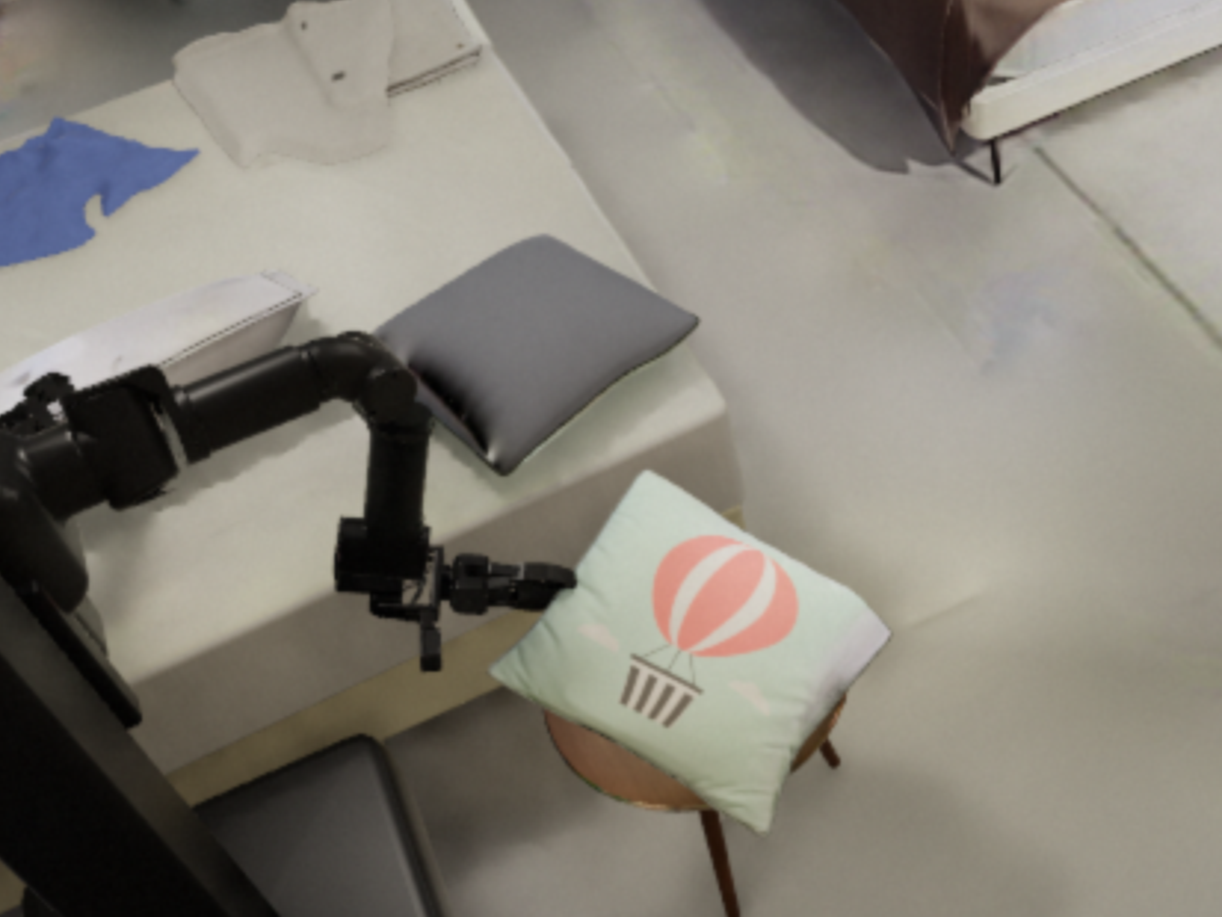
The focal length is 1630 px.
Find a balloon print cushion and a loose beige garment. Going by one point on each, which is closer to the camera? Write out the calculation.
Balloon print cushion: at (679, 655), depth ≈ 218.0 cm
Loose beige garment: at (338, 110), depth ≈ 313.4 cm
Compare the depths: 218.0 < 313.4
Answer: balloon print cushion
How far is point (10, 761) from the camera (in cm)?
171.5
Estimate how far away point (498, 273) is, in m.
2.597
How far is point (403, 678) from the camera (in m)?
2.637
